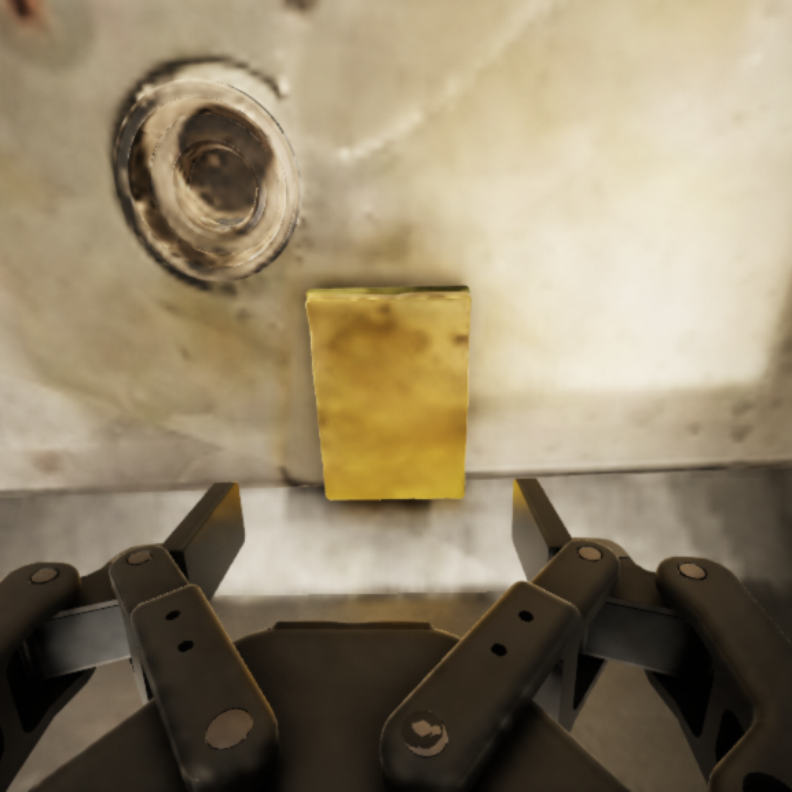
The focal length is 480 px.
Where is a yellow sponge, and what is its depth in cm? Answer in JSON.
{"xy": [403, 429], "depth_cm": 22.6}
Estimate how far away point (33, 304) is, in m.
0.23
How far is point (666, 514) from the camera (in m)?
0.25
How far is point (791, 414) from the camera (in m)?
0.24
